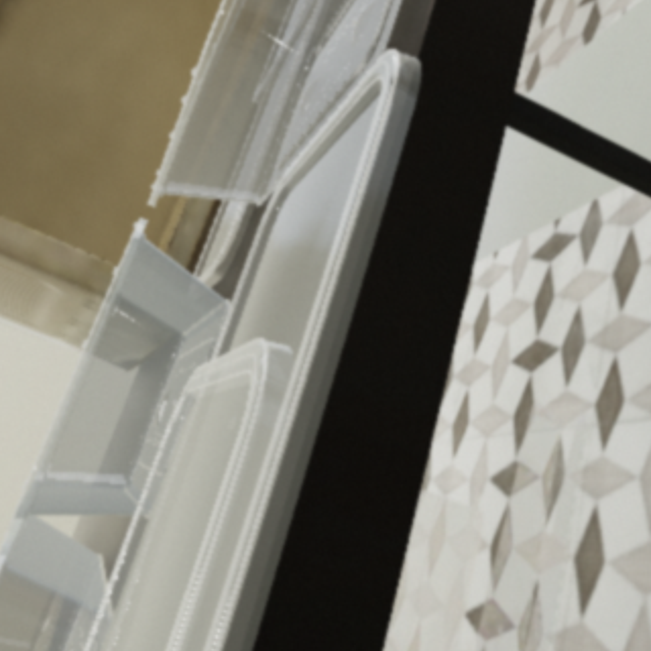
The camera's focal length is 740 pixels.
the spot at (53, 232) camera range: 0.693m
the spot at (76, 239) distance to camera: 0.699m
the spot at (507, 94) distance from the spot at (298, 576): 0.112m
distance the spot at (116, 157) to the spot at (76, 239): 0.090m
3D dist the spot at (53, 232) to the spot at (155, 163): 0.117m
